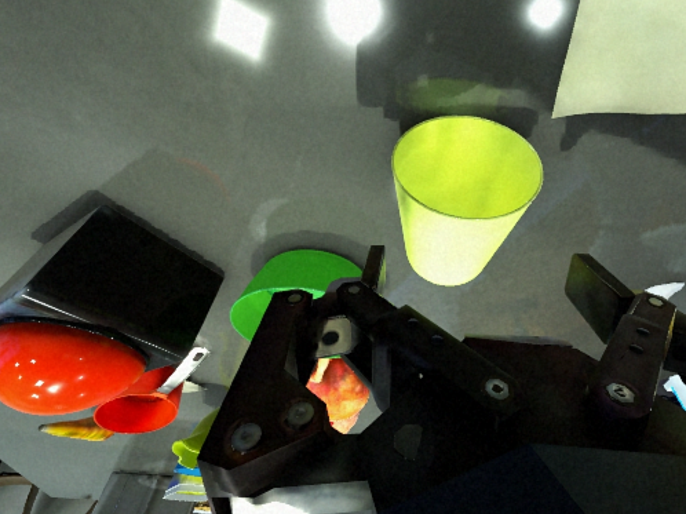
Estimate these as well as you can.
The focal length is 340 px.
Between the yellow green cup at pixel [444, 170] and the black box at pixel [83, 330], the one lying at greater depth is the black box.
From the viewpoint of this photo, the surface at [583, 109] is 16.1cm away.
The 3D distance between the yellow green cup at pixel [444, 170] and the black box at pixel [83, 330] comes to 25.1cm.
From the lens, the surface at [455, 212] is about 23.6cm away.
Looking at the surface at [576, 389] and the surface at [19, 338], what sits nearer the lens is the surface at [576, 389].
